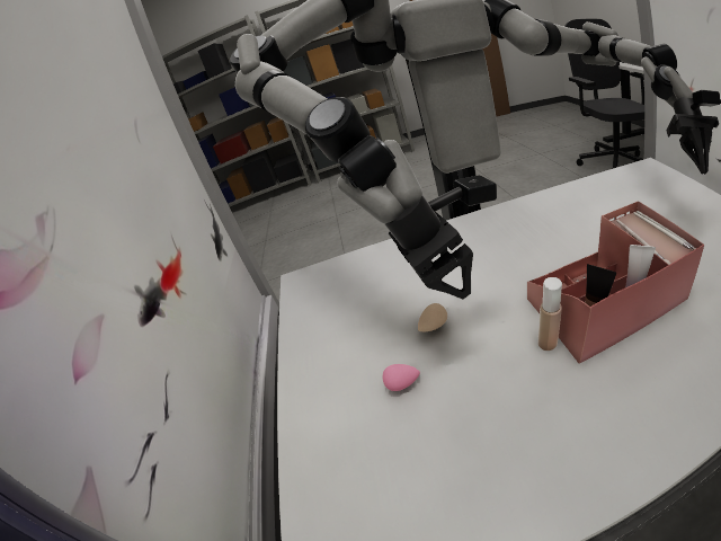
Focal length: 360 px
the pink makeup sponge seen at (395, 381) range from camera = 0.49 m
the lotion tube seen at (639, 273) → the beige makeup sponge seen at (427, 318) length = 0.33 m
range the beige foundation bottle seen at (551, 331) to the pink makeup sponge seen at (395, 381) = 0.23 m
the beige foundation bottle seen at (551, 331) distance from viewpoint = 0.45 m
the lotion tube seen at (639, 273) depth from viewpoint = 0.40 m
foreground pick, the spot at pixel (496, 259) vs the beige makeup sponge seen at (427, 318) = the beige makeup sponge seen at (427, 318)
est. distance the spot at pixel (503, 529) to the spot at pixel (492, 378) = 0.22 m
